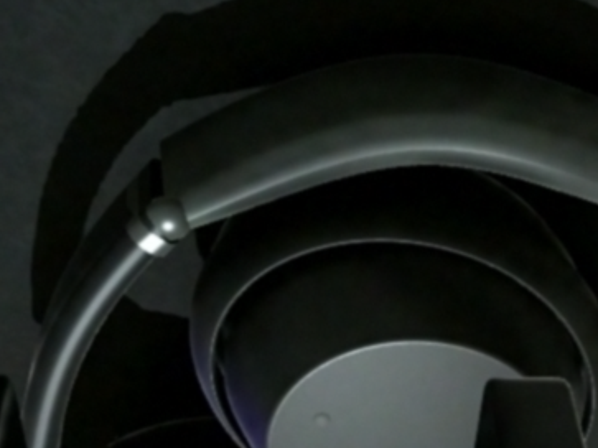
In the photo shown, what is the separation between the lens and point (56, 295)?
0.219 metres

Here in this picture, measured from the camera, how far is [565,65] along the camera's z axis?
225mm

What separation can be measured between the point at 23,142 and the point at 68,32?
0.028m

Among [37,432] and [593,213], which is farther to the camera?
[593,213]

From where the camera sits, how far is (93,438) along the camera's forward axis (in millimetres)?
288

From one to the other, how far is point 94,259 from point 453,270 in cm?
6.6

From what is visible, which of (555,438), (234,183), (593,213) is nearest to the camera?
(555,438)

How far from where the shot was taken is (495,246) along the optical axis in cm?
21.2

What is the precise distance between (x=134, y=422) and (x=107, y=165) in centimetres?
7.9

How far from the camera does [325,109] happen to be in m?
0.200

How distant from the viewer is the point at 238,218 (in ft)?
0.754

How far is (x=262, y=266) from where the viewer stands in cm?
21.2

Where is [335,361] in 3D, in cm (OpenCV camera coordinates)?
(0.6, 2.5, 20.4)

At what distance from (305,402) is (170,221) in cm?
4.3

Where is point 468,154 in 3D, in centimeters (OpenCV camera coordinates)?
(3.0, -1.2, 20.0)

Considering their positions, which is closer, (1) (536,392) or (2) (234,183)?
(1) (536,392)

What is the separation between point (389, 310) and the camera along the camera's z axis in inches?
8.01

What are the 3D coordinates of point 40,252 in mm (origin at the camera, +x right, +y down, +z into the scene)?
(-57, 6, 249)

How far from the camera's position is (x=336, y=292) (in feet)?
0.677

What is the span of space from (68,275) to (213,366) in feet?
0.112

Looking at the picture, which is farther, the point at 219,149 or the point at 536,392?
the point at 219,149

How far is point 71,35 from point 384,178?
0.216 ft

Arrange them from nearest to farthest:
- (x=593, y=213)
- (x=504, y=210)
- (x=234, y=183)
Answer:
(x=234, y=183) → (x=504, y=210) → (x=593, y=213)
